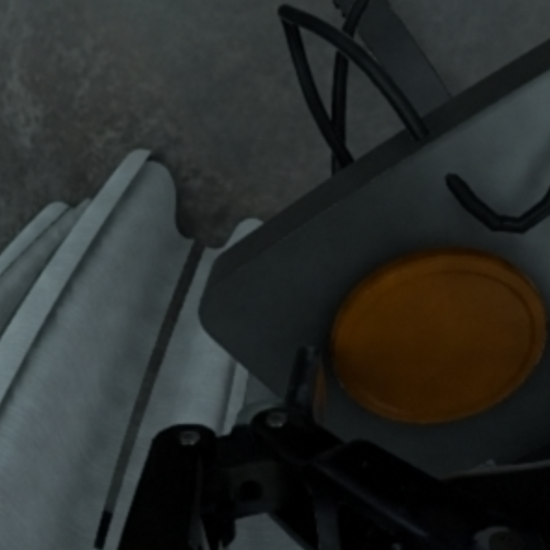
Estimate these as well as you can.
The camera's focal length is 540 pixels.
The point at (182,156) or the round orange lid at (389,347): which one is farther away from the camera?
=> the point at (182,156)
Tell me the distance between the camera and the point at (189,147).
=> 1.018 m
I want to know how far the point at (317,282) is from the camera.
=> 0.155 m
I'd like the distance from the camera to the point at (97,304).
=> 0.687 m
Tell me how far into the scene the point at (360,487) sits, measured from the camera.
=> 0.081 m
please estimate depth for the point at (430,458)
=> 0.197 m
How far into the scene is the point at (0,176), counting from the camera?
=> 1.077 m
